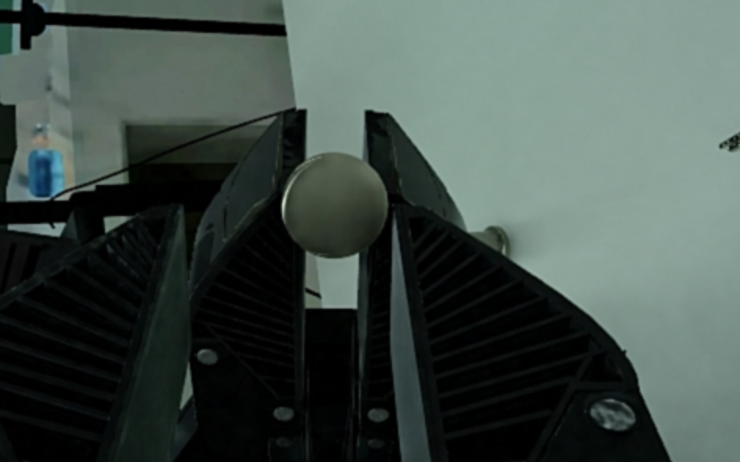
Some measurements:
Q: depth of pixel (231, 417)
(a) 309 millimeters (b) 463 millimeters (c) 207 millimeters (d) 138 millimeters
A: (c) 207 millimeters
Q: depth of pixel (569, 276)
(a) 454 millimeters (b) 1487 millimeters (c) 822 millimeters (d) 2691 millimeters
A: (a) 454 millimeters
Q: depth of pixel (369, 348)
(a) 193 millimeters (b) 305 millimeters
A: (a) 193 millimeters
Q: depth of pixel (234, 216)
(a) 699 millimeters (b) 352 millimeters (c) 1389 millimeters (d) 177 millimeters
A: (d) 177 millimeters
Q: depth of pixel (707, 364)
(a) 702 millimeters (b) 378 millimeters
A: (b) 378 millimeters
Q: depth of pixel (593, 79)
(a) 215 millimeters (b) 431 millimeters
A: (b) 431 millimeters
